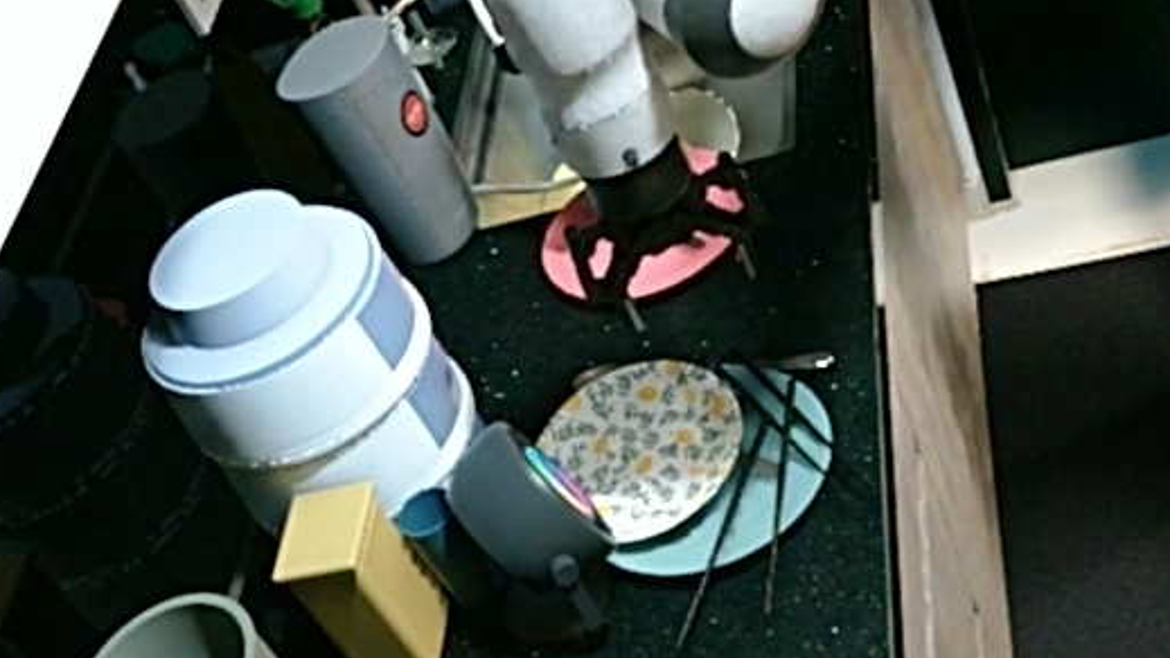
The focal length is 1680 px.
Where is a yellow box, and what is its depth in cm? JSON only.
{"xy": [355, 580], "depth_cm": 135.3}
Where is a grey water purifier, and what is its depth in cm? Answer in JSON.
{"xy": [364, 120], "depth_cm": 171.9}
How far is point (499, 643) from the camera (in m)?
1.449
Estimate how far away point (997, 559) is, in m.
2.190
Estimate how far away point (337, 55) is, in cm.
172.6
